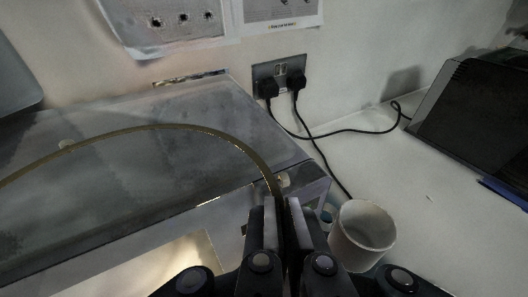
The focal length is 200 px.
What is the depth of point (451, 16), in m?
0.671
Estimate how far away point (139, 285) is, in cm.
31.4
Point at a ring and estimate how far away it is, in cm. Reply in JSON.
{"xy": [270, 179], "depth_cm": 12.3}
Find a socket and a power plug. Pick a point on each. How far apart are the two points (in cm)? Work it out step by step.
Socket: at (265, 68), depth ≈ 45.3 cm
Power plug: at (271, 86), depth ≈ 45.9 cm
Difference in the image plane ≈ 4.0 cm
Depth difference = 45.9 - 45.3 = 0.6 cm
Straight-line distance = √(difference in the image plane² + depth difference²) = √(4.0² + 0.6²) = 4.0 cm
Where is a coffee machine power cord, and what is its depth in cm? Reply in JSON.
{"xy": [269, 110], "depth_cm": 51.0}
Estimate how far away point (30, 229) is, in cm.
15.8
